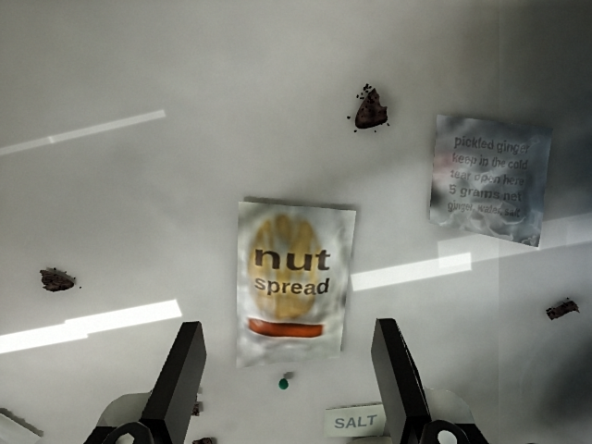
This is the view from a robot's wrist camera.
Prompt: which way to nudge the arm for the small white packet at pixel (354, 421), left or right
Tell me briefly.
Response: Right, I think.

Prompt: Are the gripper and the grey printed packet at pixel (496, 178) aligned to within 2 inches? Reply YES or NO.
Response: NO

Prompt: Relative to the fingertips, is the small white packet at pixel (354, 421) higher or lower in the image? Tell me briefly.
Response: The small white packet at pixel (354, 421) is lower in the image.

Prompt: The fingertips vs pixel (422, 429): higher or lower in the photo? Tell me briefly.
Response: In the photo, the fingertips appear higher than pixel (422, 429).

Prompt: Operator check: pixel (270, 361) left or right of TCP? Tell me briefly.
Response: Left.

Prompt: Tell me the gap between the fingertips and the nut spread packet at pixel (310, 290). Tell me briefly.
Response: Approximately 1.0 inches.

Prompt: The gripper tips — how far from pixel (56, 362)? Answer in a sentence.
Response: I'd put it at 5.5 inches.

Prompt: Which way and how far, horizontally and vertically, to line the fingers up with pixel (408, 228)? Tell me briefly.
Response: Roughly 2.1 inches right and 0.9 inches up.

